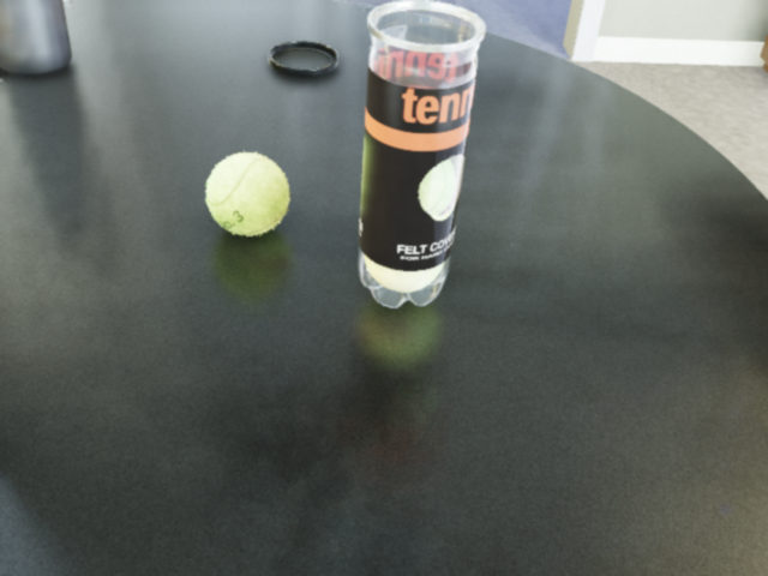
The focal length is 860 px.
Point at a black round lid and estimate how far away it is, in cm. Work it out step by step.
Position in the image: (327, 61)
Opposite edges: (268, 58), (338, 58)
Span in pixels = 338 − 268 = 70 px
Real span ≈ 8.1 cm
Depth = focal length × real span ÷ span in pixels = 860 × 8.1 ÷ 70 = 99.5 cm
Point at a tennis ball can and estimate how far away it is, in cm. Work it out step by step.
Position in the image: (399, 102)
Opposite edges: (363, 152), (464, 156)
Span in pixels = √((464 − 363)² + (156 − 152)²) = 101 px
Real span ≈ 6.9 cm
Depth = focal length × real span ÷ span in pixels = 860 × 6.9 ÷ 101 = 58.8 cm
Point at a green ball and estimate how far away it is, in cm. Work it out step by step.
Position in the image: (252, 186)
Opposite edges: (217, 163), (277, 223)
Span in pixels = √((277 − 217)² + (223 − 163)²) = 85 px
Real span ≈ 6.9 cm
Depth = focal length × real span ÷ span in pixels = 860 × 6.9 ÷ 85 = 69.8 cm
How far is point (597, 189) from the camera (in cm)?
82.0
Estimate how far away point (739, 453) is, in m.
0.567
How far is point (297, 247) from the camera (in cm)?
71.6
